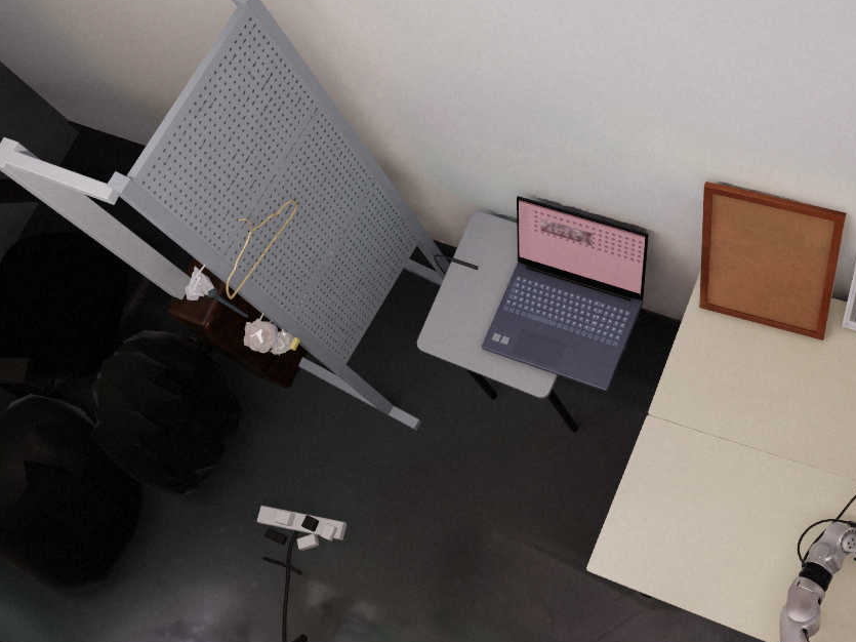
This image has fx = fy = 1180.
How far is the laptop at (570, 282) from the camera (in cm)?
306.4
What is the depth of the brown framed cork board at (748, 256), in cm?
255.8
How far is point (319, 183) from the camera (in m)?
2.88
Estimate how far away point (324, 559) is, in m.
3.70
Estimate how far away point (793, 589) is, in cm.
235.0
